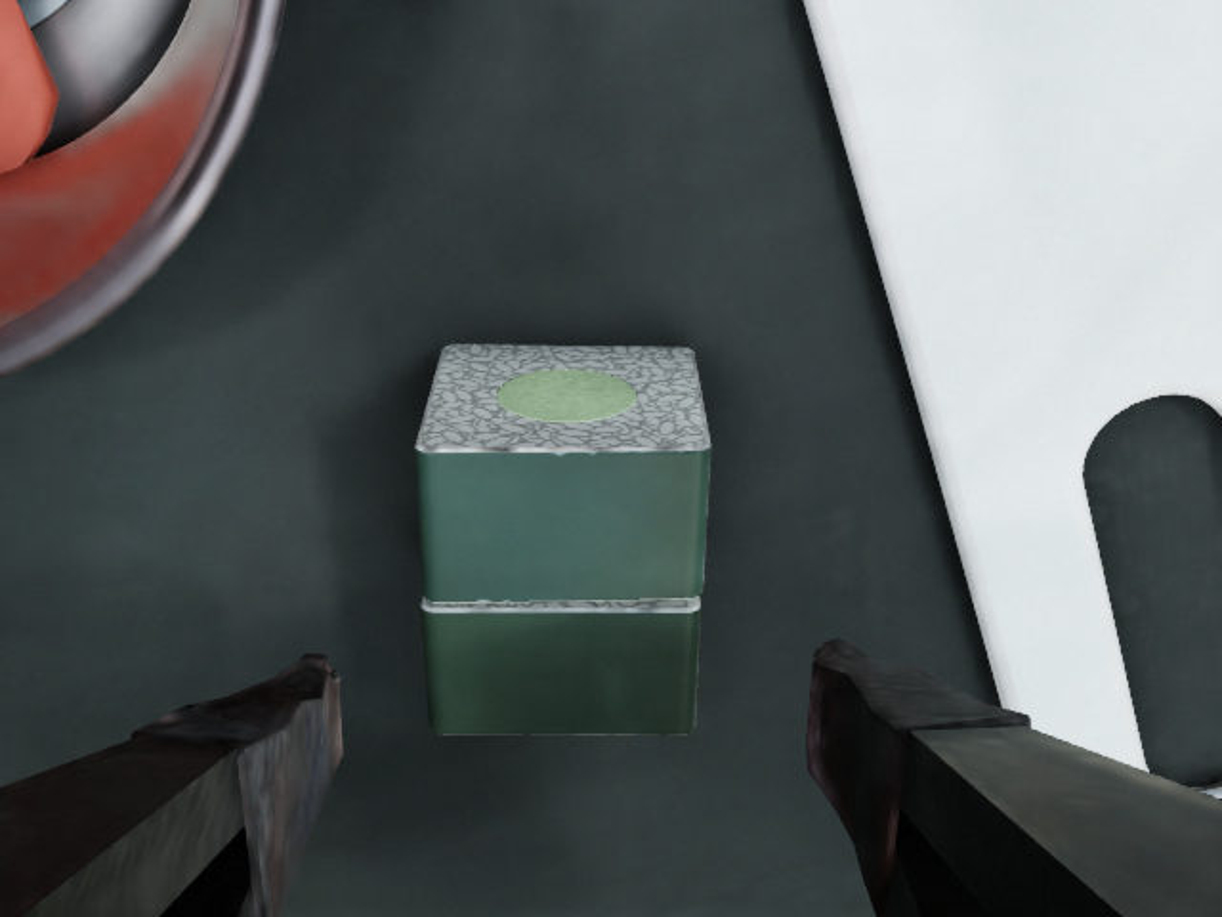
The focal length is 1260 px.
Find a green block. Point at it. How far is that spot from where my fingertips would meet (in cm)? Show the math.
Where the fingertips would meet: at (575, 677), depth ≈ 15.0 cm
Green block: at (602, 480), depth ≈ 15.6 cm
Ahead = object depth − fingertip depth = 15.6 − 15.0 = 0.6 cm
Right of the fingertips ≈ 0.3 cm
Down from the fingertips ≈ -2.3 cm
Straight-line distance = √(ahead² + right² + down²) = √(0.6² + 0.3² + (-2.3)²) = 2.4 cm
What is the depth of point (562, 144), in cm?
17.6
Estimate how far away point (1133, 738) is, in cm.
21.6
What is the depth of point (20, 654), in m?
0.213
